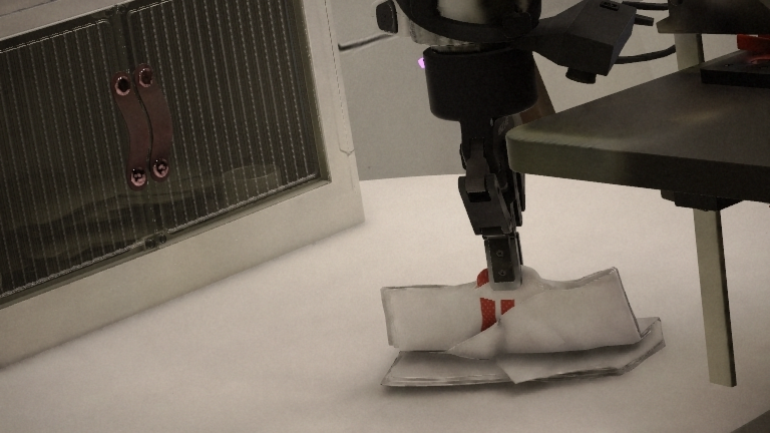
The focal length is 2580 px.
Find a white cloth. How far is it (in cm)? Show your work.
Pixel: (570, 314)
Edge pixels: (386, 328), (660, 319)
Size in the image = √((660 − 386)² + (328 − 319)²) = 274 px
True size ≈ 19.9 cm
Depth = focal length × true size ÷ size in the image = 2580 × 19.9 ÷ 274 = 187.4 cm
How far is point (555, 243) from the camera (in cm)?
213.5
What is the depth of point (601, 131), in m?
1.395
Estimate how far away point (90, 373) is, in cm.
197.2
